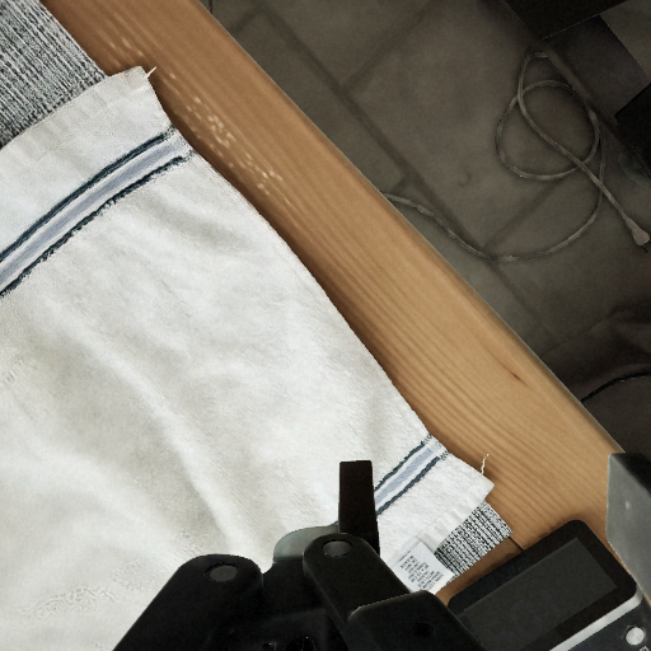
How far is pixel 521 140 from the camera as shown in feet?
3.307

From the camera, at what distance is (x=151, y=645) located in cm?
9.6

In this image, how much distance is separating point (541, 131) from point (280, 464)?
0.768 metres

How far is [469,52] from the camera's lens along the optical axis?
0.975 m

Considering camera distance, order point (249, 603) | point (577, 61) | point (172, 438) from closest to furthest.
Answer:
point (249, 603)
point (172, 438)
point (577, 61)

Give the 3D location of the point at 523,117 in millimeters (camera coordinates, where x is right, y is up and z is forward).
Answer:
(277, 291, 1001)

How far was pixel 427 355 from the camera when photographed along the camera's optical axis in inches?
15.88

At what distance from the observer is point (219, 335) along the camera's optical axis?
1.263 feet

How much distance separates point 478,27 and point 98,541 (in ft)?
2.764

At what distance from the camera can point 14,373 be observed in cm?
36.5

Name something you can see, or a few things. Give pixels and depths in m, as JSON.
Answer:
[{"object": "white power cord", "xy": [640, 240], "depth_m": 1.045}]

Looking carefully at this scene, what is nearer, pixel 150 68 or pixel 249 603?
pixel 249 603

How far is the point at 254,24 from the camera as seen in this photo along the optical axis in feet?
3.081

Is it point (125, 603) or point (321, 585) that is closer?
point (321, 585)

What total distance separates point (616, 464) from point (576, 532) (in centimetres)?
29.4

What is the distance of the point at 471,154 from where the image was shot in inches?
39.55

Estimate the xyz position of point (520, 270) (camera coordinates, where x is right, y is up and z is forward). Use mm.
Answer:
(286, 81, 1048)

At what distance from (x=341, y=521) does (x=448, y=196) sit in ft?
3.031
